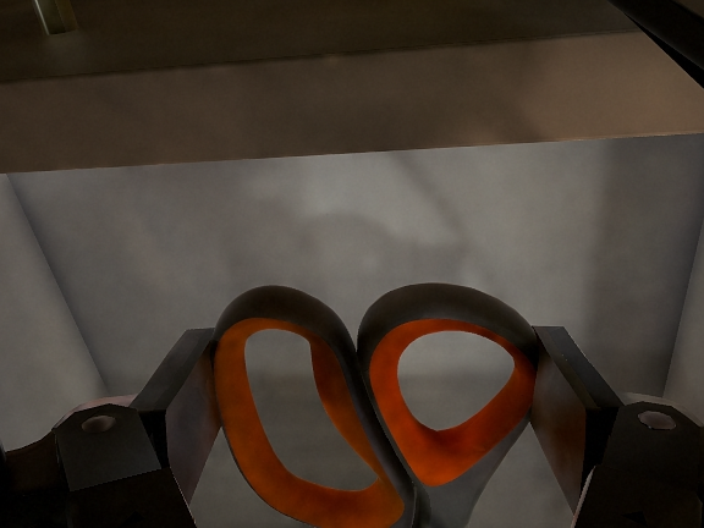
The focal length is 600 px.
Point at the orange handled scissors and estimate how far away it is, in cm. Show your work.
Position in the image: (374, 413)
Edge pixels: (217, 405), (531, 405)
Size in the image = 531 - 217 = 314 px
Physical size ≈ 6.8 cm
Distance from the camera = focal length · physical size / size in the image = 600 · 6.8 / 314 = 13.0 cm
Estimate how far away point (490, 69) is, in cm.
9.8
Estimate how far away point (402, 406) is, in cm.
13.5
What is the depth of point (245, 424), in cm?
13.5
